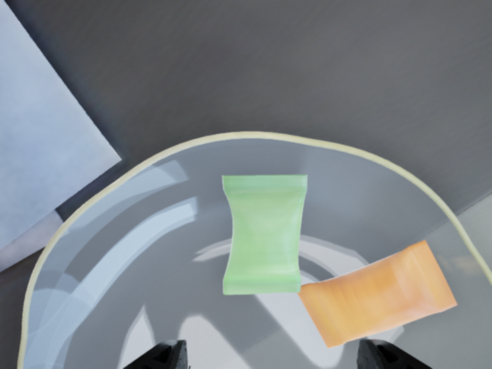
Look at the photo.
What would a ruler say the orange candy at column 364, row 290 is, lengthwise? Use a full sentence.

The estimate for the length of the orange candy at column 364, row 290 is 47 mm.

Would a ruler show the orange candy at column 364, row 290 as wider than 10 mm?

Yep

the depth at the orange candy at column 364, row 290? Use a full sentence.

Seen from the camera, the orange candy at column 364, row 290 lies at a depth of 151 mm.

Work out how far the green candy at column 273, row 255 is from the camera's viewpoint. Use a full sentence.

Seen from the camera, the green candy at column 273, row 255 lies at a depth of 150 mm.

